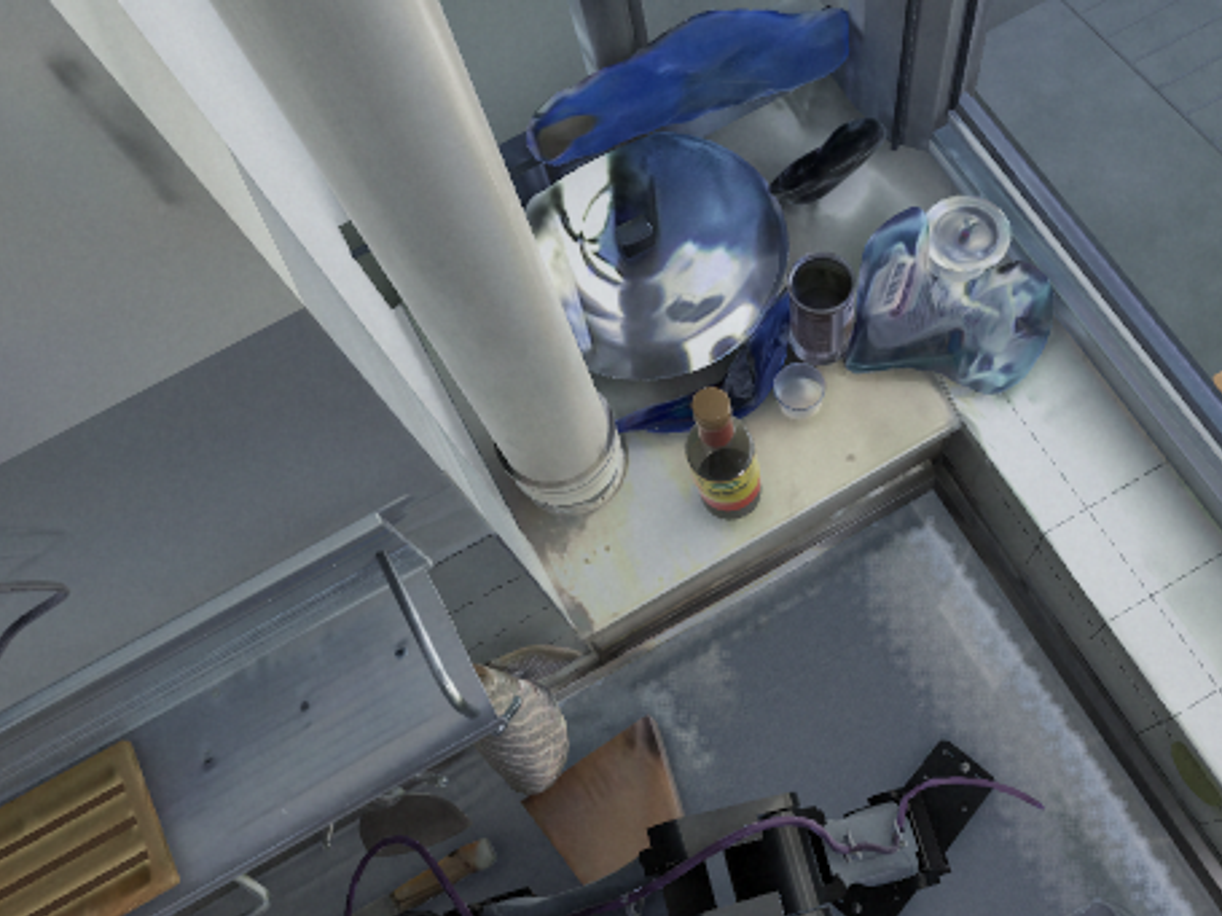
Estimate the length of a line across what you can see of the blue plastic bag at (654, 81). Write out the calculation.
True size ≈ 34.5 cm
Edges: (529, 122), (848, 18)
Size in pixels = √((848 - 529)² + (122 - 18)²) = 336 px
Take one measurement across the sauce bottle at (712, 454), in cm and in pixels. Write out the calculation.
True size ≈ 5.9 cm
Edges: (687, 461), (754, 445)
Size in pixels = √((754 - 687)² + (461 - 445)²) = 69 px
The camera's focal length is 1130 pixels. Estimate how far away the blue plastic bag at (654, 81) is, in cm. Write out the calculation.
Depth = focal length · true size / size in pixels = 1130 · 34.5 / 336 = 116.0 cm
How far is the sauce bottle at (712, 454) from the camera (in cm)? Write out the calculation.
Depth = focal length · true size / size in pixels = 1130 · 5.9 / 69 = 96.6 cm
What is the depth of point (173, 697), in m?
0.725
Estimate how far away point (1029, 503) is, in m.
1.088
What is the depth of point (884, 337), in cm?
111.5
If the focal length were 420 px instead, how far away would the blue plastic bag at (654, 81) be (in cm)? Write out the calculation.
Depth = focal length · true size / size in pixels = 420 · 34.5 / 336 = 43.1 cm
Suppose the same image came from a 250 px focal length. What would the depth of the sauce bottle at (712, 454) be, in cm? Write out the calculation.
Depth = focal length · true size / size in pixels = 250 · 5.9 / 69 = 21.4 cm
